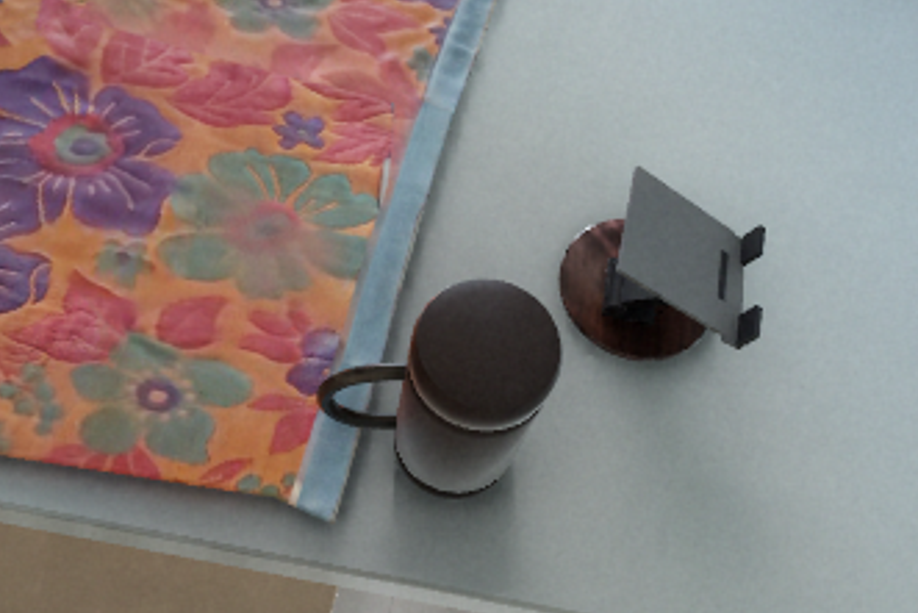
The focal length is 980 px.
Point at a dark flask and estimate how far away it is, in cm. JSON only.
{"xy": [450, 475], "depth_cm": 47.6}
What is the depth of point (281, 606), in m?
0.756
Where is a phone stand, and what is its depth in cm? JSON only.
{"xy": [636, 303], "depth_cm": 57.0}
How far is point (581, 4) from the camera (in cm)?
69.7
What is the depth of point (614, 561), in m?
0.520
